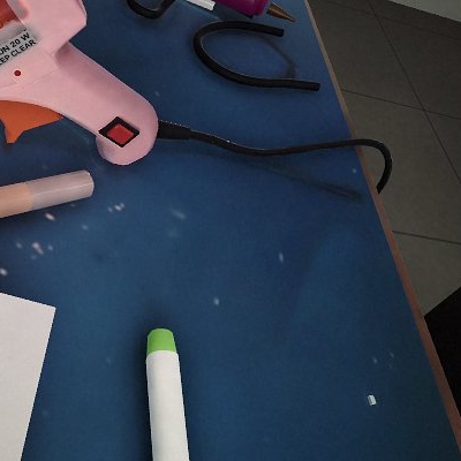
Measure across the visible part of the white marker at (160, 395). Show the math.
Physical span: about 1.1 cm
Edge pixels: (148, 396), (181, 394)
Span in pixels = sqrt((181 - 148)^2 + (396 - 394)^2) = 33 px
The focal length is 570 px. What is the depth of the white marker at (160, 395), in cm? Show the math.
Distance from the camera = focal length * physical span / span in pixels = 570 * 1.1 / 33 = 19.0 cm
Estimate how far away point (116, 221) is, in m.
0.25
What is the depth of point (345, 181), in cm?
32.4
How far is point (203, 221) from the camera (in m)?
0.27
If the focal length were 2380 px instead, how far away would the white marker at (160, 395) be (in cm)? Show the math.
Distance from the camera = focal length * physical span / span in pixels = 2380 * 1.1 / 33 = 79.3 cm
